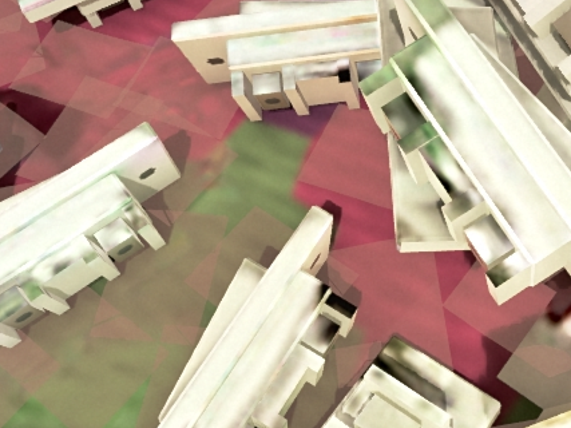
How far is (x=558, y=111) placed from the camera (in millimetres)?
152

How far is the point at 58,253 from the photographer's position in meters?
0.157

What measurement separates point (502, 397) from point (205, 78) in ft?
0.312

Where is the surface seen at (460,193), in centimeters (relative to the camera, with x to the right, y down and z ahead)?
(2.3, -0.3, 10.5)

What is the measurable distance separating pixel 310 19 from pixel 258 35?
1.1cm

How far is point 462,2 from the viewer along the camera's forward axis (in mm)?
143

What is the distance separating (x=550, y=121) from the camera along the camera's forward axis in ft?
0.340

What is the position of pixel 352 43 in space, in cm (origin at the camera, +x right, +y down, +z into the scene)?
(1.3, -3.4, 16.2)

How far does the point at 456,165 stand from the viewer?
106mm

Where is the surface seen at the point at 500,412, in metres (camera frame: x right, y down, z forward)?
(0.038, 0.035, 0.140)

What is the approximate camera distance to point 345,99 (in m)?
0.171

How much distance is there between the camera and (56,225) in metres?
0.156

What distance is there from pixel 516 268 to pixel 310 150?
0.268ft

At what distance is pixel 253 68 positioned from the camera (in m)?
0.167

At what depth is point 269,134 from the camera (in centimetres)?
18.0
